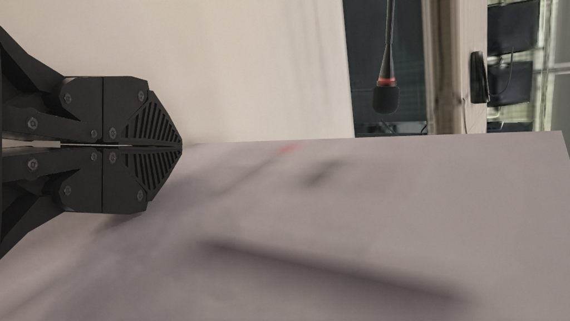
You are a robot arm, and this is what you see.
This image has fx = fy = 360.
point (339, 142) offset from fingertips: Right by 10.4 cm, up by 0.2 cm, forward by 0.8 cm
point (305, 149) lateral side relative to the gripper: Right
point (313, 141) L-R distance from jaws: Right by 8.8 cm
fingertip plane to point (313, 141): 1.9 cm
